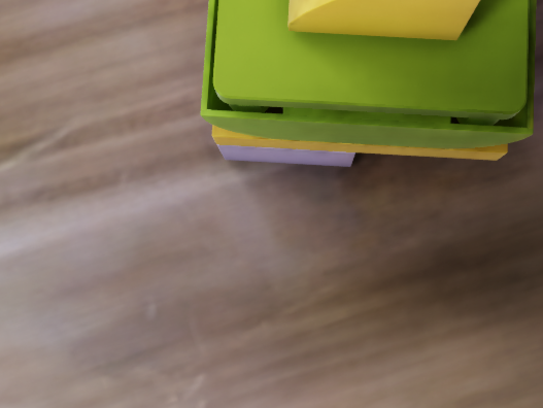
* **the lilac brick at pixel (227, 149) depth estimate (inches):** 7.5
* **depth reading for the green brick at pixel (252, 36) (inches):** 6.0
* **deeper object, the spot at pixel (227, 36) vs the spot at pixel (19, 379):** spot at pixel (19, 379)
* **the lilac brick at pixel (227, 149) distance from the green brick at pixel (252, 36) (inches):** 1.7
